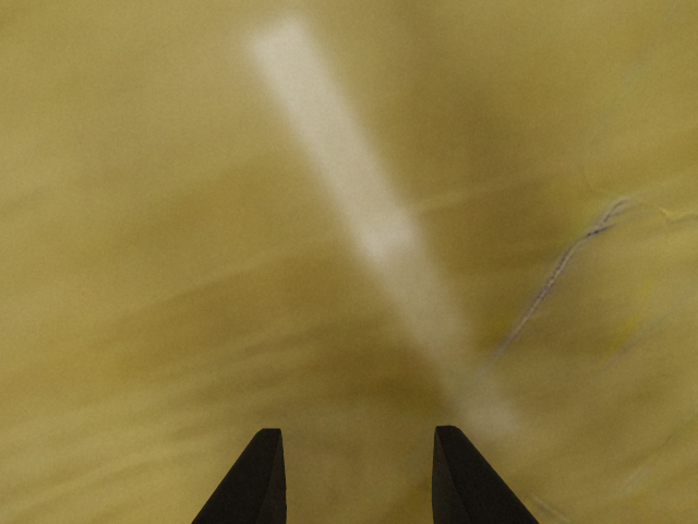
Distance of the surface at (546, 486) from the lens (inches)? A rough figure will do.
Approximately 7 inches.
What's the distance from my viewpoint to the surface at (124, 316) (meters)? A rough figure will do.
Its depth is about 0.18 meters.
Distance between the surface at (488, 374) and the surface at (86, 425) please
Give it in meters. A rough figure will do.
My estimate is 0.10 meters.
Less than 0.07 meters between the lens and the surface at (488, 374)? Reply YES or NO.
NO.
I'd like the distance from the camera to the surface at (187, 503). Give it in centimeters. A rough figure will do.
I'd estimate 19 centimeters.
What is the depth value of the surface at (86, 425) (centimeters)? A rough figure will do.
It's 18 centimeters away.
